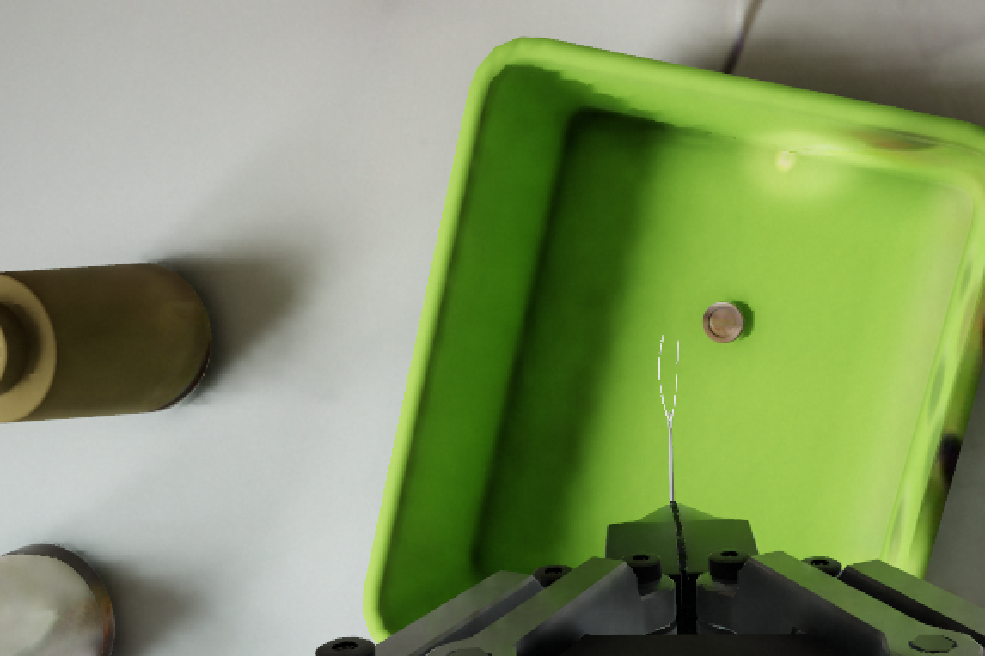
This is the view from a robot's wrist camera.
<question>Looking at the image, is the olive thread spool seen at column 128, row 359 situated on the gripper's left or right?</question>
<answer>Left.</answer>
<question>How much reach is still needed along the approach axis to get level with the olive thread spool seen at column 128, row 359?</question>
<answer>About 0.068 m.</answer>
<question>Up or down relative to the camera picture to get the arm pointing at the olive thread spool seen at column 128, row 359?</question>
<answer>Up.</answer>
